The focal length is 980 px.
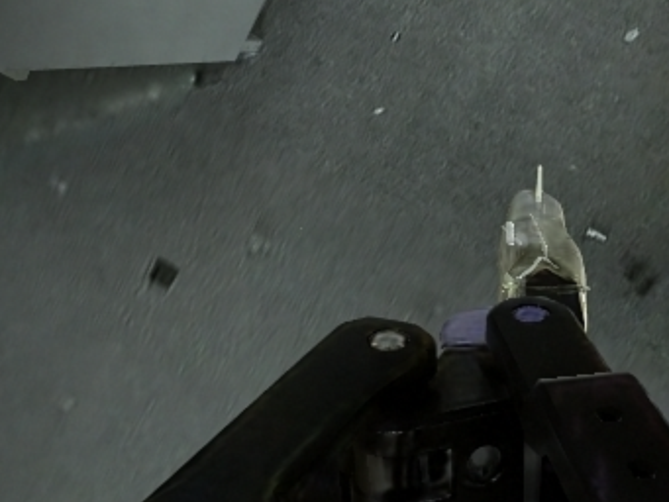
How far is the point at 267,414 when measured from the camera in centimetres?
10.7

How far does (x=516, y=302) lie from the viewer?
0.415 feet

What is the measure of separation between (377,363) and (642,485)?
3.9 centimetres

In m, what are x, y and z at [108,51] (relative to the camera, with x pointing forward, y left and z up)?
(0.839, 0.186, 0.166)

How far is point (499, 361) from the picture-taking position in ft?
0.386

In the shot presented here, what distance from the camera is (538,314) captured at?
0.404 ft

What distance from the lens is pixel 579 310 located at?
0.420 ft

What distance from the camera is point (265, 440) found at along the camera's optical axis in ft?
0.337

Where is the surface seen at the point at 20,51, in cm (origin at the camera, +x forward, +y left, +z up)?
(72.0, 22.0, 14.1)

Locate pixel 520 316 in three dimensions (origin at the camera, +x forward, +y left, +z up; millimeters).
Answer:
(123, -24, -8)

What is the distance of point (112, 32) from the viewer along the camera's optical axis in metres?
0.825

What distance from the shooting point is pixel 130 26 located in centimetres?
84.7

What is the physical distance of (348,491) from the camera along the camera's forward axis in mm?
129

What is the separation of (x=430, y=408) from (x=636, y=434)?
0.098ft
